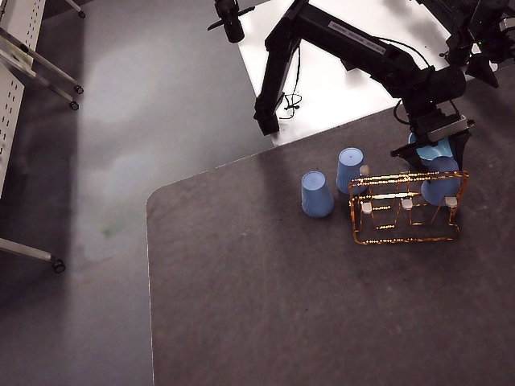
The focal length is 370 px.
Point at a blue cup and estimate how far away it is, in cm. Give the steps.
Pixel: (315, 189)
Opposite edges: (301, 194), (331, 194)
Size in pixels = 331 - 301 = 30 px
True size ~ 7.4 cm
Depth = focal length * true size / size in pixels = 370 * 7.4 / 30 = 91.3 cm
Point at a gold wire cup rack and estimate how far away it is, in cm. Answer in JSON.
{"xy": [455, 204], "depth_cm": 73.5}
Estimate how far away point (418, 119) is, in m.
0.741
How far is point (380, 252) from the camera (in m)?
0.867
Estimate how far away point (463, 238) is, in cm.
84.0
